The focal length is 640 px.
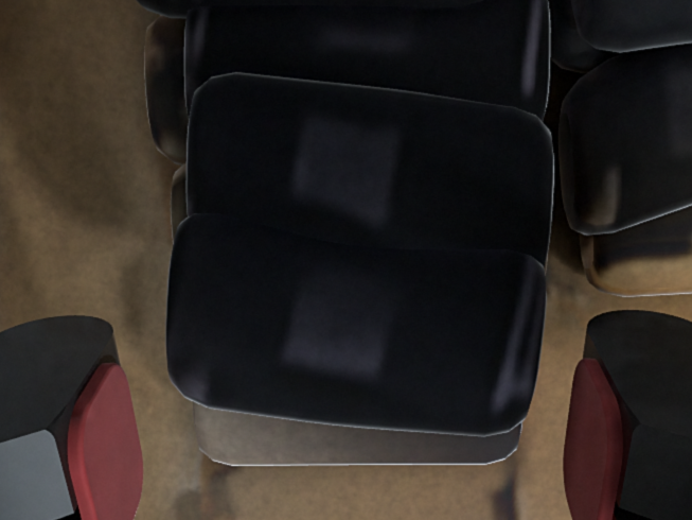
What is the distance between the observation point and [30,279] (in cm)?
18.6

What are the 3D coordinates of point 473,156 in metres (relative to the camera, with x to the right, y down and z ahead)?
(0.025, -0.020, 0.127)

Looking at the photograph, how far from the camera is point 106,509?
11.8 cm

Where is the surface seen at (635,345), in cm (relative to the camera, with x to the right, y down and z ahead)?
(5.7, 1.7, 12.4)

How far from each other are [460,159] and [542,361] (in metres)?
0.078

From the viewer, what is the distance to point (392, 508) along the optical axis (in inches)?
7.11

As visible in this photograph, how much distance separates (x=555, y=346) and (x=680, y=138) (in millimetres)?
64

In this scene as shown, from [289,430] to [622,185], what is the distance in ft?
0.323

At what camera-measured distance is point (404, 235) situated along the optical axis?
0.127 metres

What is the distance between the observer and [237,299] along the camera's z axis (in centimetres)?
12.6

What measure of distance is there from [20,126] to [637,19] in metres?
0.157

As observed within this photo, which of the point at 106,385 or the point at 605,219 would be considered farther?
the point at 605,219

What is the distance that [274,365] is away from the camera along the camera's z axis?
0.127 metres

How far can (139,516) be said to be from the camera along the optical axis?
0.603 feet

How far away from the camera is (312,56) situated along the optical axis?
0.443ft

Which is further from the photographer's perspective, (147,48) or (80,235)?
(80,235)

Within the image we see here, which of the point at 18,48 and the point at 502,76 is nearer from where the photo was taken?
the point at 502,76

